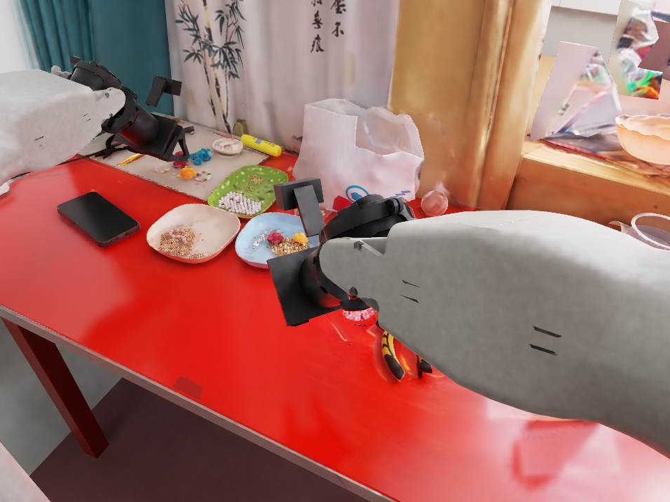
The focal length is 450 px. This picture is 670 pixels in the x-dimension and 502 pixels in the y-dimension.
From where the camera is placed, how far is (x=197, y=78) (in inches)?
38.93

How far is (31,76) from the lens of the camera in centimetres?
58.0

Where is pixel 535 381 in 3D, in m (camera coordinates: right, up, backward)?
(0.095, -0.062, -0.213)

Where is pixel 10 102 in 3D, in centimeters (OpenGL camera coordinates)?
(-37.2, 17.0, -52.5)

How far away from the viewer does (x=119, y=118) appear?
0.705 m

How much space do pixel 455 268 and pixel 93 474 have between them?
129.8 centimetres

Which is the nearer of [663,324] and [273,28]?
[663,324]

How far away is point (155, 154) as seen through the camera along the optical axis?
76.1 cm

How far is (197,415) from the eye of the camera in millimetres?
1315

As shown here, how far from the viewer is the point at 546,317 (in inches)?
8.06

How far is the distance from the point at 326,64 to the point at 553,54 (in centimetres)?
78.0

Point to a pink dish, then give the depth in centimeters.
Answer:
(220, 233), 78.0 centimeters

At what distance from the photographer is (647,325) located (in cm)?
18.0

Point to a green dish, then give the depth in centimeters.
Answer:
(241, 173), 92.4 centimeters

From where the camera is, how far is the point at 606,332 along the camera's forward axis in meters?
0.190

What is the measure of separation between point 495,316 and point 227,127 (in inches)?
37.22

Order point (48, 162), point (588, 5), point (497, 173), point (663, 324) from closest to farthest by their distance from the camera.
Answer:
point (663, 324), point (48, 162), point (497, 173), point (588, 5)

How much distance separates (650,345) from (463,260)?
86 millimetres

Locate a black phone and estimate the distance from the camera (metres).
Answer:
(115, 224), 0.768 metres

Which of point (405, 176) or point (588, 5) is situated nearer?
point (405, 176)
